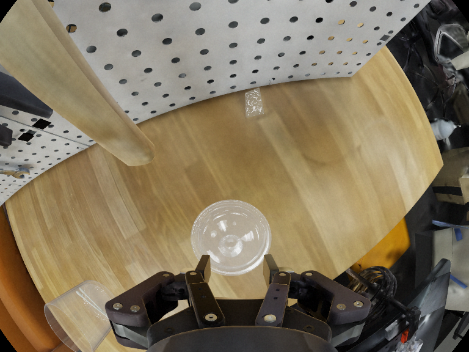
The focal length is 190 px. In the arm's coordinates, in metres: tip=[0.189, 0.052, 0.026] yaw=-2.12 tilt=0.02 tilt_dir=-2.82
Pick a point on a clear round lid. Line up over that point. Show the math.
Clear round lid: pixel (239, 240)
Spot straight below the gripper: (236, 252)
Error right in the picture ≈ 0.002 m
Error up in the picture ≈ 0.019 m
Picture right, in the arm's axes = (cos(yaw), sin(yaw)) = (cos(-2.12), sin(-2.12)) = (-0.522, -0.853)
Picture up, in the arm's axes = (-sin(yaw), cos(yaw)) = (0.853, -0.522)
Move = error right × picture right + error up × picture up = 0.002 × (-0.522, -0.853) + 0.019 × (0.853, -0.522) = (0.015, -0.012) m
Target = tip + move = (0.189, 0.052) + (0.015, -0.012) = (0.204, 0.040) m
Distance to move = √(0.015² + (-0.012)²) = 0.019 m
Lined up before the move (within 0.02 m)? 0.019 < 0.02, so yes
